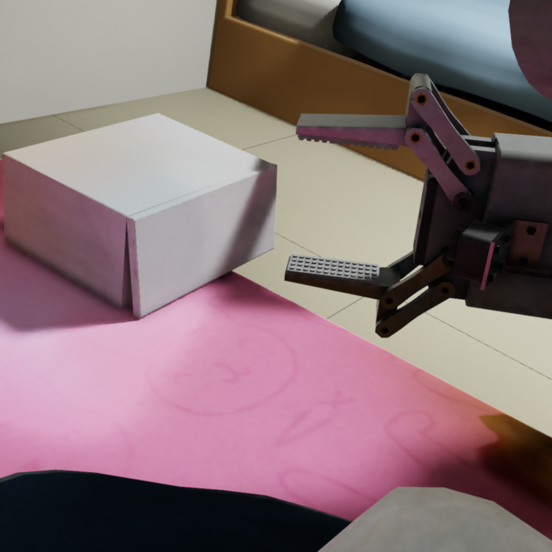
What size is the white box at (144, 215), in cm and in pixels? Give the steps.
Physical span: about 13.9 cm
Edge pixels: (18, 248), (276, 182)
Span in pixels = sqrt((276 - 18)^2 + (248 - 182)^2) = 266 px
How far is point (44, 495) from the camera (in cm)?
19.5
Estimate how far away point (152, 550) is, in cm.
18.8
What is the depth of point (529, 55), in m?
0.237
